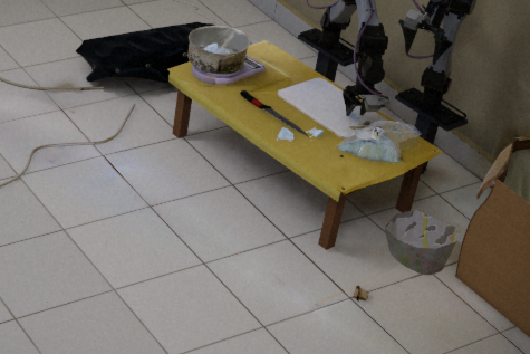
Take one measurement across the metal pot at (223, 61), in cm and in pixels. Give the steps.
Actual size ≈ 18.6 cm
Opposite edges: (188, 47), (246, 51)
Size in the image = sqrt((246 - 188)^2 + (51 - 47)^2) = 58 px
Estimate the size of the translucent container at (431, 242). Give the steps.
Actual size ≈ 21.2 cm
Opposite edges: (386, 224), (449, 256)
Size in the image = sqrt((449 - 386)^2 + (256 - 224)^2) = 71 px
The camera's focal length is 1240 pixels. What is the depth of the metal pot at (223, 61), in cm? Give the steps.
Depth = focal length * actual size / size in the image = 1240 * 18.6 / 58 = 397.7 cm
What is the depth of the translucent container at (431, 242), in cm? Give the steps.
Depth = focal length * actual size / size in the image = 1240 * 21.2 / 71 = 370.3 cm
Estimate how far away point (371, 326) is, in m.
3.437
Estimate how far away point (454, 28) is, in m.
3.765
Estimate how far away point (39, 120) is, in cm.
410.8
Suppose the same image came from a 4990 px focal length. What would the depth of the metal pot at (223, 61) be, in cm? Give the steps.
Depth = focal length * actual size / size in the image = 4990 * 18.6 / 58 = 1600.2 cm
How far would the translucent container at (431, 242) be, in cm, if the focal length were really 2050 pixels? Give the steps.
Depth = focal length * actual size / size in the image = 2050 * 21.2 / 71 = 612.1 cm
